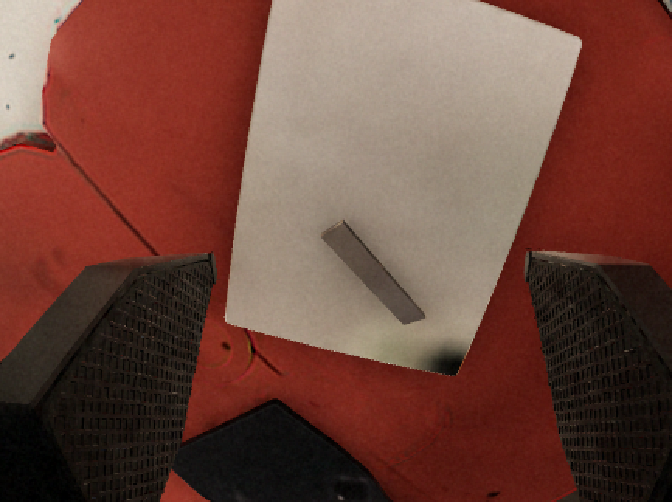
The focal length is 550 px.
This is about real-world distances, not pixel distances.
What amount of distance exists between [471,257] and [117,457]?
0.294ft

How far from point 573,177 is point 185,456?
0.137 metres

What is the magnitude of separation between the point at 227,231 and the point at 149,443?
0.072 metres

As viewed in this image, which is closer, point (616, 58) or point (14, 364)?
point (14, 364)

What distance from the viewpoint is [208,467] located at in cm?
16.3

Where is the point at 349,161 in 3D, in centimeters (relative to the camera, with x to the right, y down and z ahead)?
(0.3, -1.9, 11.4)

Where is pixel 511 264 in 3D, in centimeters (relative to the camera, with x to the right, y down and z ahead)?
(4.2, 0.4, 12.8)

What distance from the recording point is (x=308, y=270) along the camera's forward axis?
0.126 metres

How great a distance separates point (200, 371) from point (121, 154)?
63 mm

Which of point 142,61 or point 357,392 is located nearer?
point 142,61

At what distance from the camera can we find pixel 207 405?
0.506 ft

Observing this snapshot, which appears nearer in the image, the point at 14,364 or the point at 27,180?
the point at 14,364

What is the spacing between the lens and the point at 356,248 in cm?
12.1

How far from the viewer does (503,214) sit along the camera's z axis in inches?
4.60

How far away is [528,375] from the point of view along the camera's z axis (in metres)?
0.143

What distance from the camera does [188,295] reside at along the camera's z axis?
0.079 m

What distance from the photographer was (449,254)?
0.122 meters
